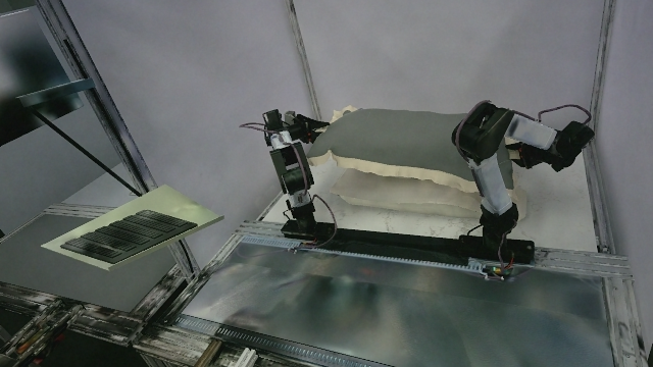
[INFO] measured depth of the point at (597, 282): 0.987 m
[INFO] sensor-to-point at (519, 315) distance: 0.958 m
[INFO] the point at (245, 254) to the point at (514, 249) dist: 0.863 m
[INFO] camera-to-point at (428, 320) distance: 1.003 m
